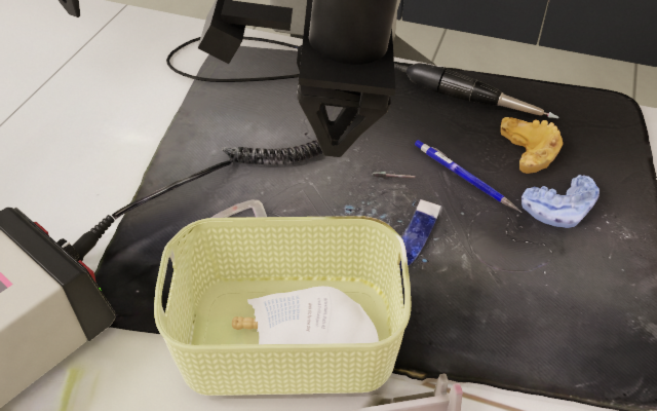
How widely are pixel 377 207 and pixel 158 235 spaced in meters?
0.205

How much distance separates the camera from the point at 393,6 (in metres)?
0.453

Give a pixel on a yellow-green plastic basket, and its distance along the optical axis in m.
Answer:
[213, 349], 0.454 m

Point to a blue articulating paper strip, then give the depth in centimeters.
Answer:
(425, 218), 62.9 centimeters

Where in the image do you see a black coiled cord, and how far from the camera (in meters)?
(280, 154), 0.678 meters

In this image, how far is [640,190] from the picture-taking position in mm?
664

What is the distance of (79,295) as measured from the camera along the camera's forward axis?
1.657 feet

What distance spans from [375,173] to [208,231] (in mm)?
202

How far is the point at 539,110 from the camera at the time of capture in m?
0.728

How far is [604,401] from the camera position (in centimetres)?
51.1

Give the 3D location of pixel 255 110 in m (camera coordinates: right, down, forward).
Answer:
(-0.081, -0.104, 0.749)

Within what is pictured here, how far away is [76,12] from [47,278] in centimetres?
27.6

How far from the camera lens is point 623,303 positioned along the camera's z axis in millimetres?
572

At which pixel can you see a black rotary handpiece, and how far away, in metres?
[447,87], 0.749 metres

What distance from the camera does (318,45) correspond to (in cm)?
47.0

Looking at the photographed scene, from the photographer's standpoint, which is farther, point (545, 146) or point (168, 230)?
point (545, 146)

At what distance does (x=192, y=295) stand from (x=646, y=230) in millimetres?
413

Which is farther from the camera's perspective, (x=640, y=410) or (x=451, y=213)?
(x=451, y=213)

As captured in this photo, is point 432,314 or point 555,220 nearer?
point 432,314

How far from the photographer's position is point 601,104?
75.6cm

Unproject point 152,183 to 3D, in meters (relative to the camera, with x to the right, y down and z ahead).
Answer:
(-0.173, -0.022, 0.671)

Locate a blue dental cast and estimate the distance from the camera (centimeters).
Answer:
(574, 201), 61.5 centimeters
